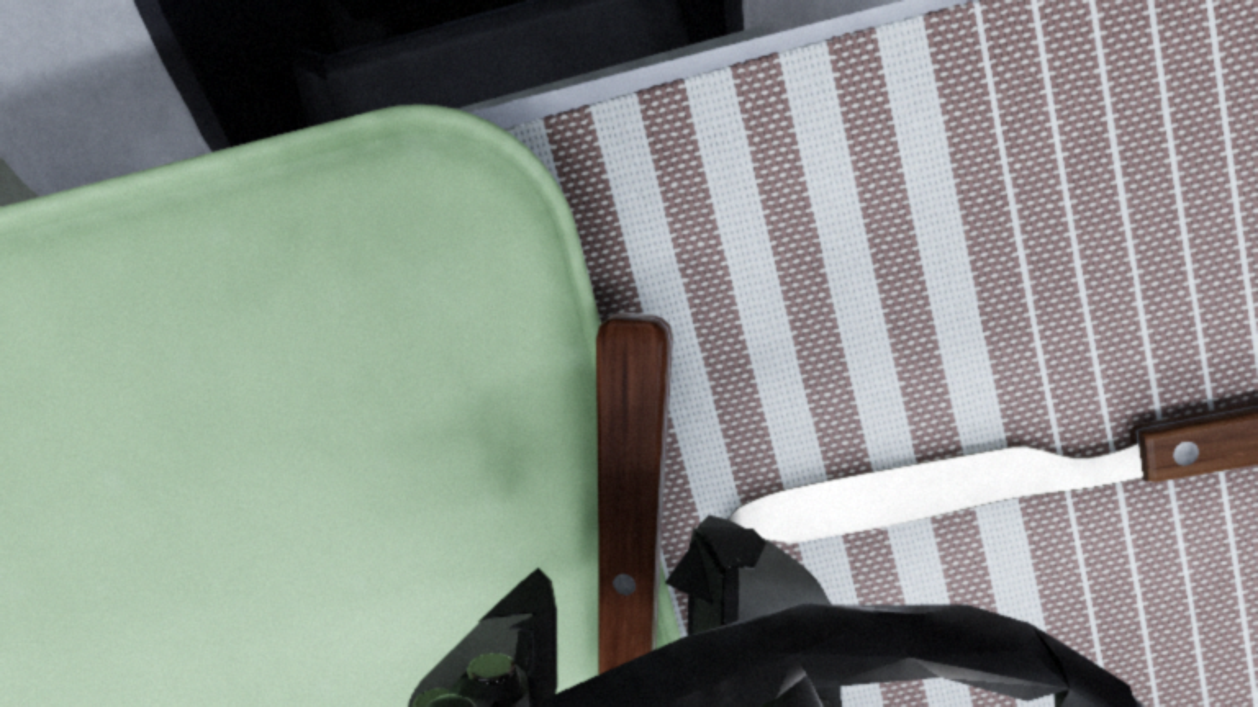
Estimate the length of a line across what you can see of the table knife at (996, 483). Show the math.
Real span ~ 1.3 cm
Endpoints: (990, 450), (1000, 502)
Apparent span = sqrt((1000 - 990)**2 + (502 - 450)**2) = 53 px
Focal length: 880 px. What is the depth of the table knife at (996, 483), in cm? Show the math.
Distance = focal length * real span / apparent span = 880 * 1.3 / 53 = 21.6 cm
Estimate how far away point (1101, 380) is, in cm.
21.7
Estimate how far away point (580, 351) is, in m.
0.21
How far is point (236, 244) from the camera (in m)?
0.21
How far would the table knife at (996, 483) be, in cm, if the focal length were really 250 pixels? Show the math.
Distance = focal length * real span / apparent span = 250 * 1.3 / 53 = 6.1 cm
